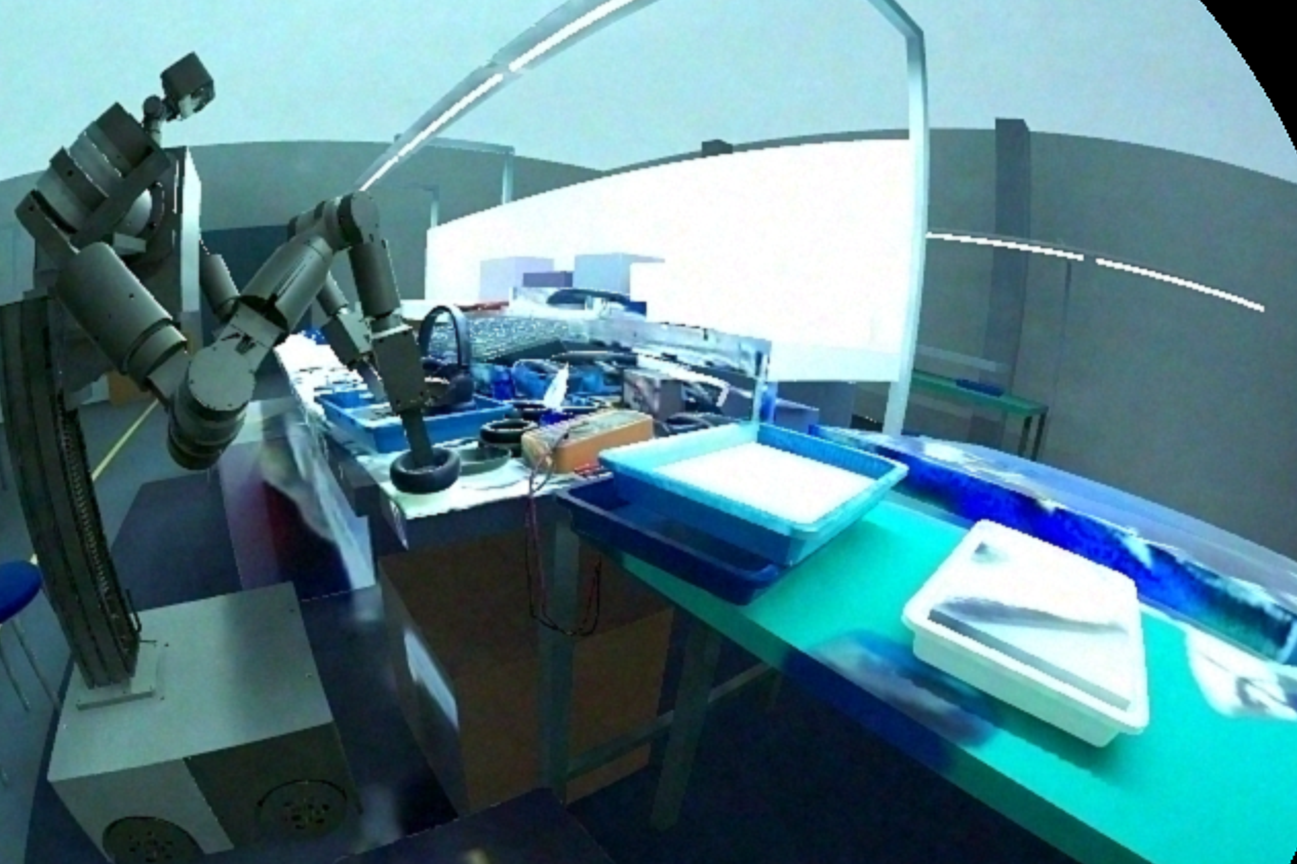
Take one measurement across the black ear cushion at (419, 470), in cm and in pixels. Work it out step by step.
Actual size ≈ 8.2 cm
Edges: (390, 470), (461, 470)
Apparent size = 461 - 390 = 71 px
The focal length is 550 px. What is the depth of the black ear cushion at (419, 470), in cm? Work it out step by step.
Depth = focal length × actual size / apparent size = 550 × 8.2 / 71 = 63.5 cm
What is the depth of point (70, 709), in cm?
66.5
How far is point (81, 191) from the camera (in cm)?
29.5
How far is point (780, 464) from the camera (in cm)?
66.9
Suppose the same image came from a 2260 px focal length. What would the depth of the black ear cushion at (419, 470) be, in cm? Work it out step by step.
Depth = focal length × actual size / apparent size = 2260 × 8.2 / 71 = 261.0 cm
